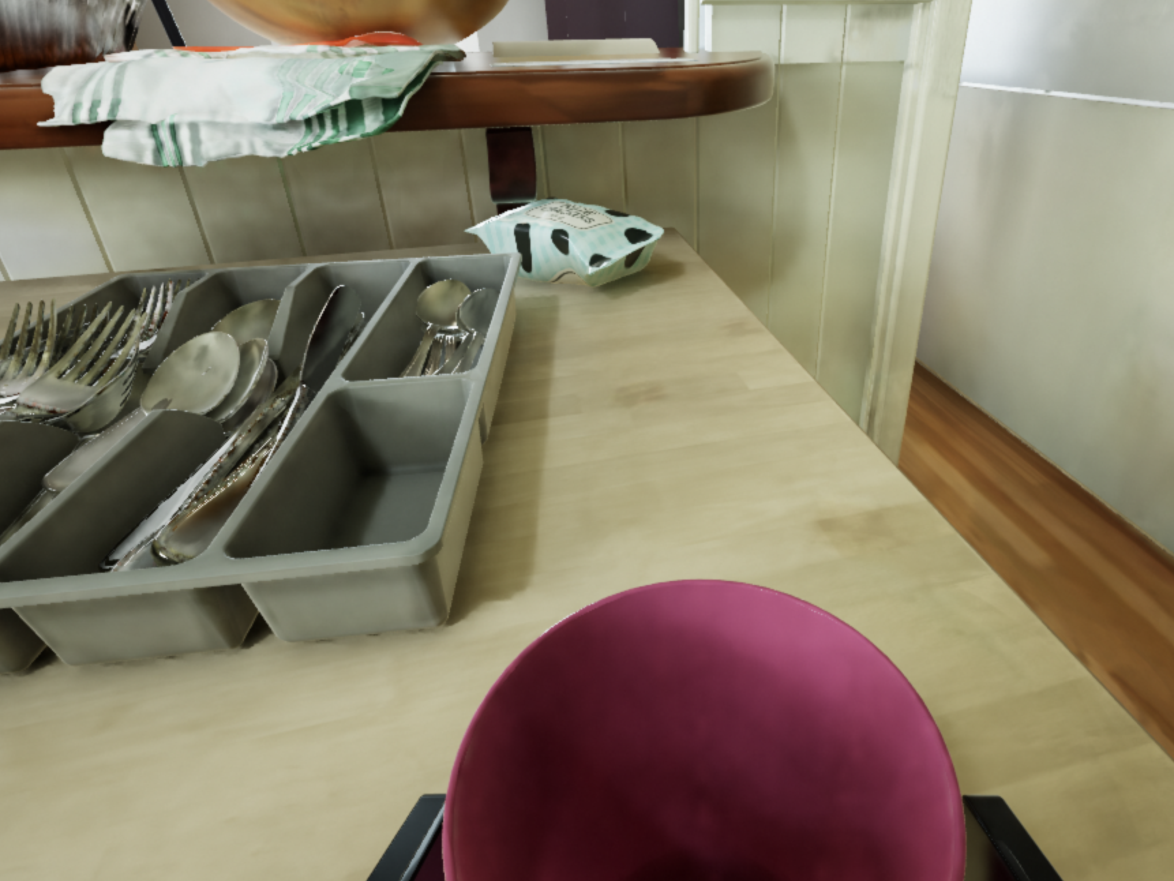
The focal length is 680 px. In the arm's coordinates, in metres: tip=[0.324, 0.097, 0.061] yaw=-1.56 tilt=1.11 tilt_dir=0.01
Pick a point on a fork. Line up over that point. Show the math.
Fork: pixel (67, 396)
Spot straight below the gripper: below the image
Offset right in the image: about -0.304 m
Offset up in the image: about 0.211 m
Image right, in the arm's axes = (cos(yaw), sin(yaw)) = (cos(-1.56), sin(-1.56)) = (0.011, -1.000)
Image up, in the arm's axes = (-sin(yaw), cos(yaw)) = (1.000, 0.011)
Move = offset right * image right + offset up * image up = -0.304 * (0.011, -1.000) + 0.211 * (1.000, 0.011) = (0.208, 0.306) m
New position = tip + move = (0.324, 0.097) + (0.208, 0.306) = (0.532, 0.403) m
Length of the move = sqrt(0.208^2 + 0.306^2) = 0.370 m
Lined up before the move (within 0.02 m)? 0.370 >= 0.02, so no
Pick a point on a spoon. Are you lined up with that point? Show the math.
Spoon: pixel (449, 295)
Spot straight below the gripper: below the image
Offset right in the image: about -0.164 m
Offset up in the image: about 0.357 m
Image right, in the arm's axes = (cos(yaw), sin(yaw)) = (cos(-1.56), sin(-1.56)) = (0.011, -1.000)
Image up, in the arm's axes = (-sin(yaw), cos(yaw)) = (1.000, 0.011)
Move = offset right * image right + offset up * image up = -0.164 * (0.011, -1.000) + 0.357 * (1.000, 0.011) = (0.355, 0.168) m
New position = tip + move = (0.324, 0.097) + (0.355, 0.168) = (0.679, 0.265) m
Length of the move = sqrt(0.355^2 + 0.168^2) = 0.393 m
Lined up (within 0.02 m)? 0.393 >= 0.02, so no
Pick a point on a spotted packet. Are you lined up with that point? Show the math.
Spotted packet: pixel (576, 228)
Spot straight below the gripper: below the image
Offset right in the image: about -0.085 m
Offset up in the image: about 0.422 m
Image right, in the arm's axes = (cos(yaw), sin(yaw)) = (cos(-1.56), sin(-1.56)) = (0.011, -1.000)
Image up, in the arm's axes = (-sin(yaw), cos(yaw)) = (1.000, 0.011)
Move = offset right * image right + offset up * image up = -0.085 * (0.011, -1.000) + 0.422 * (1.000, 0.011) = (0.421, 0.090) m
New position = tip + move = (0.324, 0.097) + (0.421, 0.090) = (0.745, 0.187) m
Length of the move = sqrt(0.421^2 + 0.090^2) = 0.431 m
Lined up (within 0.02 m)? 0.431 >= 0.02, so no
